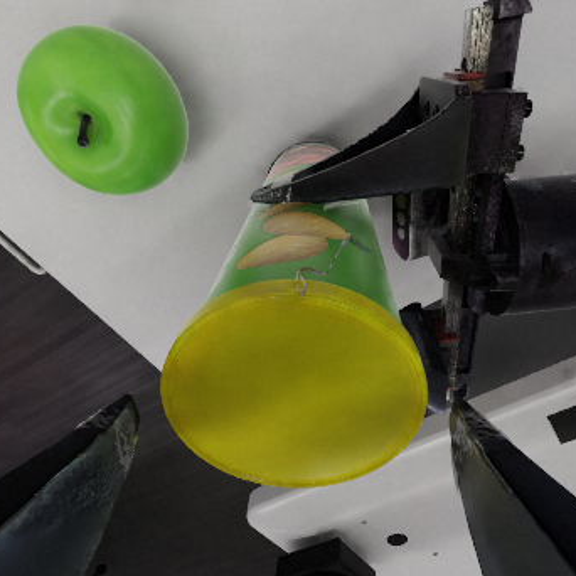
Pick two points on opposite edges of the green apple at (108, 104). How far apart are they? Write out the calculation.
Physical size ≈ 7.5 cm
Edge pixels: (50, 163), (154, 59)
Size in the image = sqrt((154 - 50)^2 + (163 - 59)^2) = 147 px
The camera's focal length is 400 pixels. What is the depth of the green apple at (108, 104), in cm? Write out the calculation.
Depth = focal length * physical size / size in the image = 400 * 7.5 / 147 = 20.4 cm
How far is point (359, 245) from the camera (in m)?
0.132
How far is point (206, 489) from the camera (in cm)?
156.9
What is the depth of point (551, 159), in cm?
26.7
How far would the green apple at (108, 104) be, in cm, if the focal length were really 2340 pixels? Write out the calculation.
Depth = focal length * physical size / size in the image = 2340 * 7.5 / 147 = 119.4 cm
